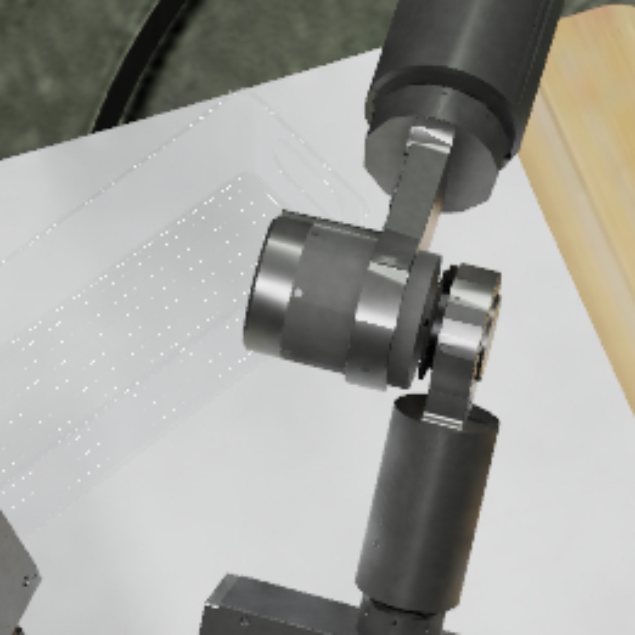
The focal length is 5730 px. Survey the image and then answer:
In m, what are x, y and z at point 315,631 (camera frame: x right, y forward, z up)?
(-0.001, 2.471, -0.135)

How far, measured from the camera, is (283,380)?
2.811 m

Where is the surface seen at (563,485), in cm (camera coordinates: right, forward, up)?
(11.9, 277.9, -8.1)

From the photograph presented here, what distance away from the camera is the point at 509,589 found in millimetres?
2750

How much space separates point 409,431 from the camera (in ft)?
8.003

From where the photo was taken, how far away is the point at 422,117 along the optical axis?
2483 millimetres

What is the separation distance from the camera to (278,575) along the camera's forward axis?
2.755 m

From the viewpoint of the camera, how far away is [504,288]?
9.304ft

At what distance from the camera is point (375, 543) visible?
8.068 ft

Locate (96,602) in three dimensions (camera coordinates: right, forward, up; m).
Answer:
(-0.106, 2.749, -0.137)

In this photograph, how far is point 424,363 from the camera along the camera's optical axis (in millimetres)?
2432

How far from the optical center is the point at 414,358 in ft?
8.002
